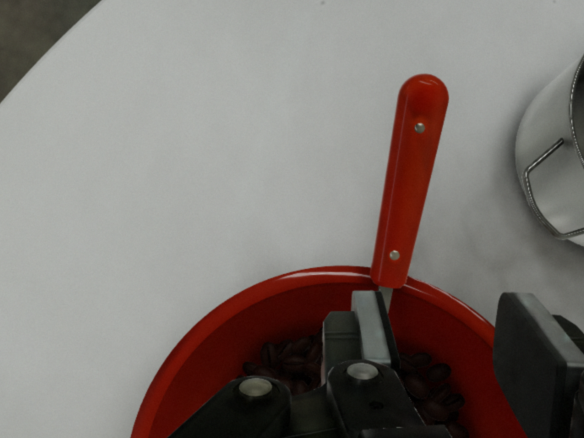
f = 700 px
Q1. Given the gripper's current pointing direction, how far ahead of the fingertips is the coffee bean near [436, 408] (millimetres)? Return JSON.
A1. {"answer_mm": 102}

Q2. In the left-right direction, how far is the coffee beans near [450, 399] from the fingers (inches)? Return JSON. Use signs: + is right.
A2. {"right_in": 1.2}

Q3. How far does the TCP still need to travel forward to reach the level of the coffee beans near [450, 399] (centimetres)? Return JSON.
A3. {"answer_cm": 10.6}

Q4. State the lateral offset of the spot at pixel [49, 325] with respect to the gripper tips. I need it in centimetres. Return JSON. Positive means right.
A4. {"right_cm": -14.6}

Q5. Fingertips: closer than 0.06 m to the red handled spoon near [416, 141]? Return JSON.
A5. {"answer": false}

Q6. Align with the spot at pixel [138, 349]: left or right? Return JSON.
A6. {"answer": "left"}

